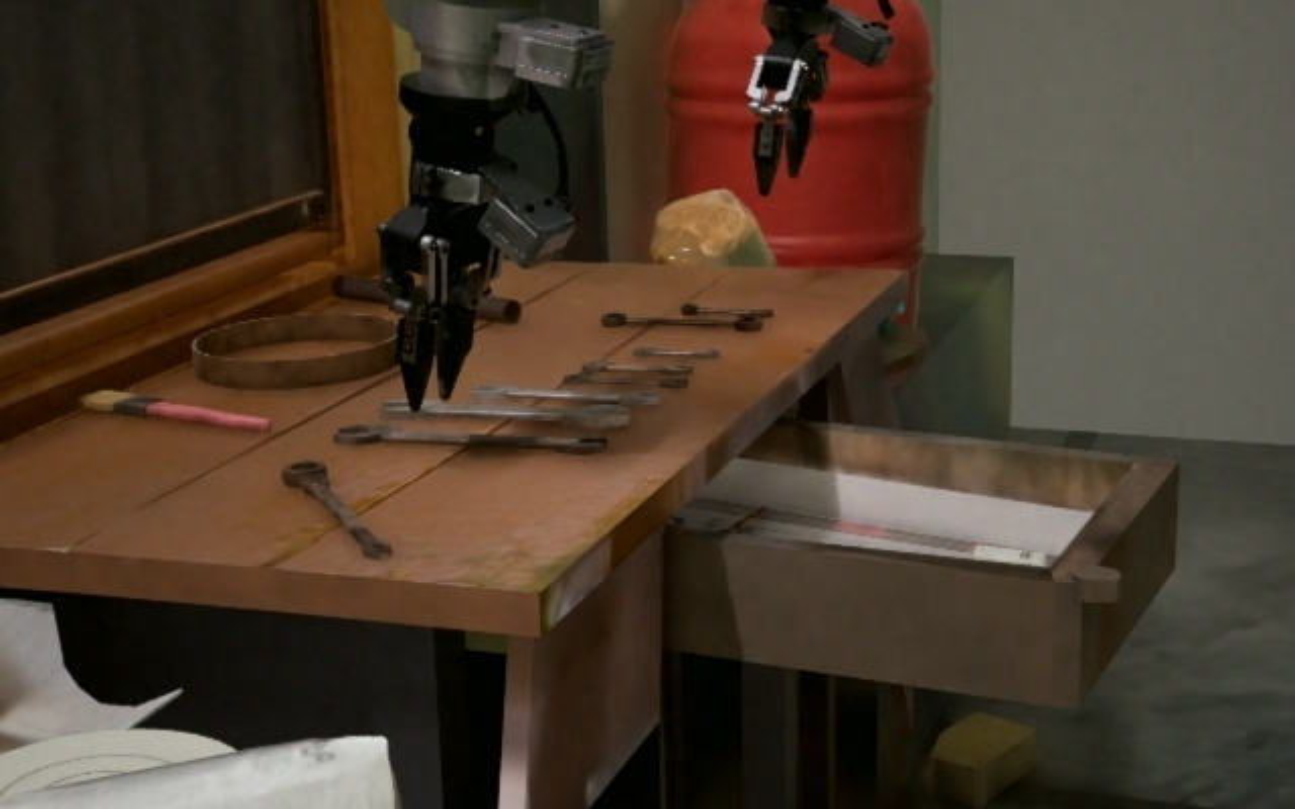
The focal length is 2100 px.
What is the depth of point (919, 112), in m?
2.31
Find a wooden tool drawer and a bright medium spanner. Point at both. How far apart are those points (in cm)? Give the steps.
Wooden tool drawer: at (798, 595), depth ≈ 131.0 cm
Bright medium spanner: at (488, 393), depth ≈ 145.5 cm
Difference in the image plane ≈ 24.0 cm
Depth difference = 145.5 - 131.0 = 14.5 cm
Straight-line distance = √(difference in the image plane² + depth difference²) = √(24.0² + 14.5²) = 28.0 cm
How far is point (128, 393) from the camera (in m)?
1.49
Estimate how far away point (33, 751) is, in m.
1.07
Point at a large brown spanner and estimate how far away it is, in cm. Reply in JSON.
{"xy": [573, 445], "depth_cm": 131.1}
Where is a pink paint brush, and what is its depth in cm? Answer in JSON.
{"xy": [183, 413], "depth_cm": 143.1}
